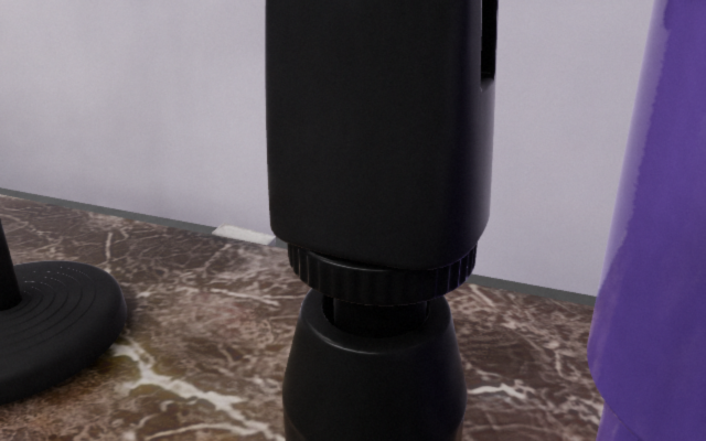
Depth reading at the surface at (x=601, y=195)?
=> 0.338 m or so.
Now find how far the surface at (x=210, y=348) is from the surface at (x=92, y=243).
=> Looks like 0.166 m.
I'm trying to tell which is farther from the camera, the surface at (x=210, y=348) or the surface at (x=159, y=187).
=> The surface at (x=159, y=187) is deeper.
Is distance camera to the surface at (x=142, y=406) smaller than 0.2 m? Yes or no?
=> No.
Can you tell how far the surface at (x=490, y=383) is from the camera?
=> Close to 0.273 m.
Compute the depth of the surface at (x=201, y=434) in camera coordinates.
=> 0.244 m from the camera.
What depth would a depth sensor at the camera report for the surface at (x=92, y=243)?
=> 0.404 m.
